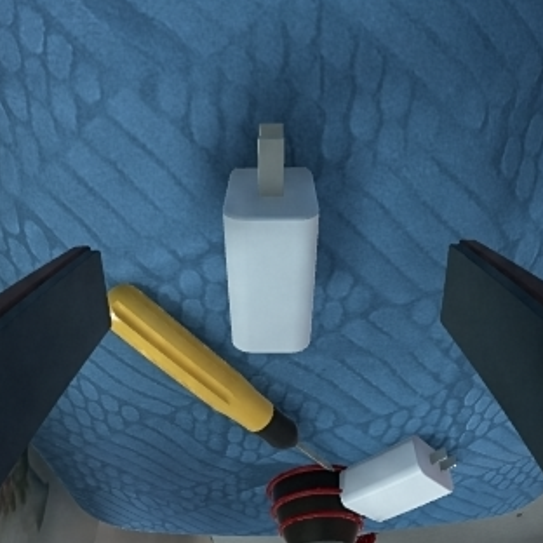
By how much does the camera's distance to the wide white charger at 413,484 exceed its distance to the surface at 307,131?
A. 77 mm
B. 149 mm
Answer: A
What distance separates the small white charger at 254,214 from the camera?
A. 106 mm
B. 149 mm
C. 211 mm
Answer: A
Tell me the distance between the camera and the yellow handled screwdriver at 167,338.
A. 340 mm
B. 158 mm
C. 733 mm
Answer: B
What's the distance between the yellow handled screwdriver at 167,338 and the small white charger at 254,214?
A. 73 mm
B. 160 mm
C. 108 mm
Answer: A
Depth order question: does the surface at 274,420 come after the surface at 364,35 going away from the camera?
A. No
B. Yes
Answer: B
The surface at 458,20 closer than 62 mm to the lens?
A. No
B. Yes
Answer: A
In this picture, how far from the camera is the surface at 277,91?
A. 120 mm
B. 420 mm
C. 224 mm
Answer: A
